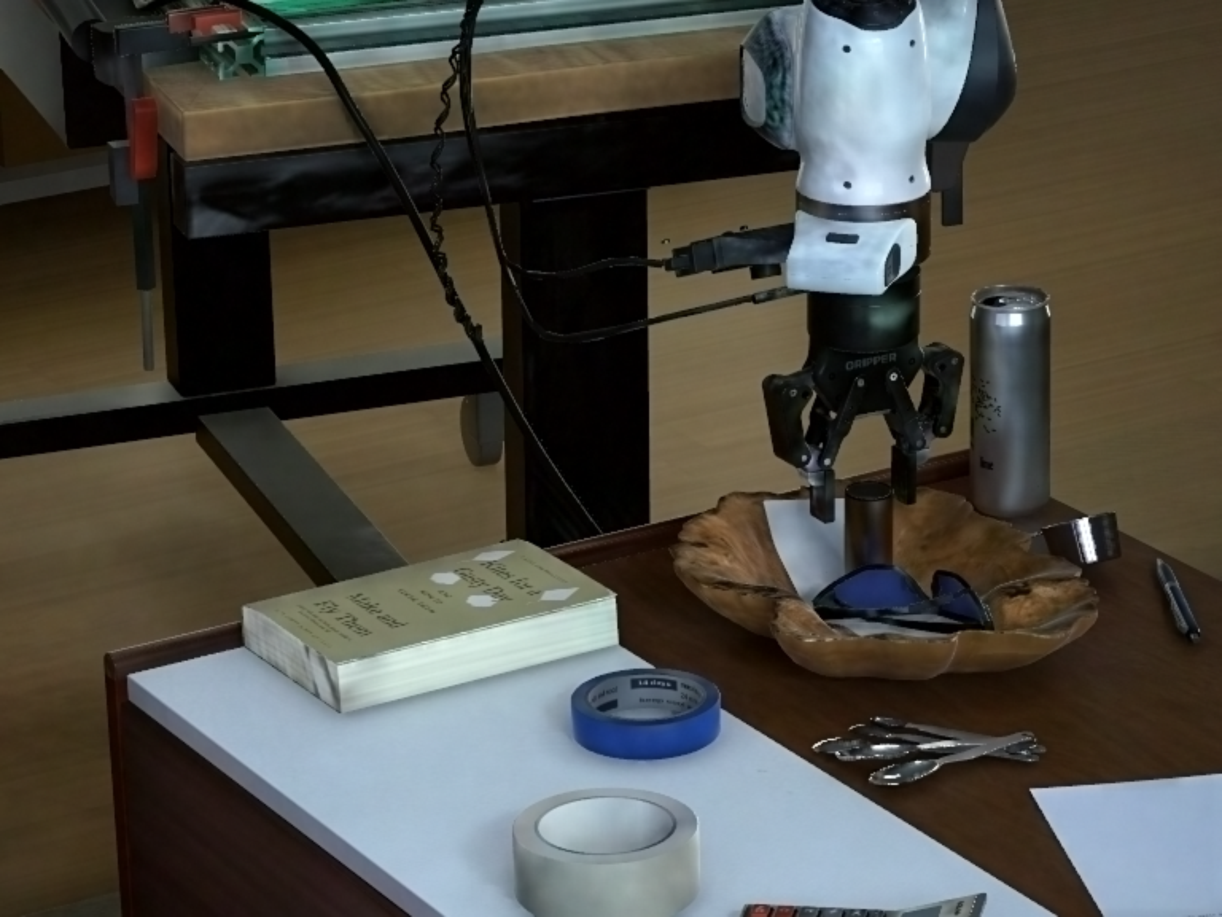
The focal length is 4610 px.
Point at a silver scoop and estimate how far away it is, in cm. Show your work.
Position in the image: (1081, 551)
Edge pixels: (1048, 550), (1118, 533)
Apparent size = sqrt((1118 - 1048)^2 + (550 - 533)^2) = 72 px
Real size: about 4.8 cm
Depth = focal length * real size / apparent size = 4610 * 4.8 / 72 = 307.3 cm
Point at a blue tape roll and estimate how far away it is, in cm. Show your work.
Position in the image: (642, 685)
Edge pixels: (571, 714), (720, 714)
Apparent size = 720 - 571 = 149 px
Real size: about 9.4 cm
Depth = focal length * real size / apparent size = 4610 * 9.4 / 149 = 290.8 cm
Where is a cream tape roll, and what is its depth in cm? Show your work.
Position in the image: (645, 877)
Edge pixels: (512, 852), (699, 852)
Apparent size = 699 - 512 = 187 px
Real size: about 10.9 cm
Depth = focal length * real size / apparent size = 4610 * 10.9 / 187 = 268.7 cm
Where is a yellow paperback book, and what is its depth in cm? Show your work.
Position in the image: (478, 604)
Edge pixels: (269, 664), (602, 584)
Apparent size = sqrt((602 - 269)^2 + (664 - 584)^2) = 342 px
Real size: about 22.7 cm
Depth = focal length * real size / apparent size = 4610 * 22.7 / 342 = 306.0 cm
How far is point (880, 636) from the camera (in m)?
2.922
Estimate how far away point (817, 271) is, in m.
2.933
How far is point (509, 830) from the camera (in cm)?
278.5
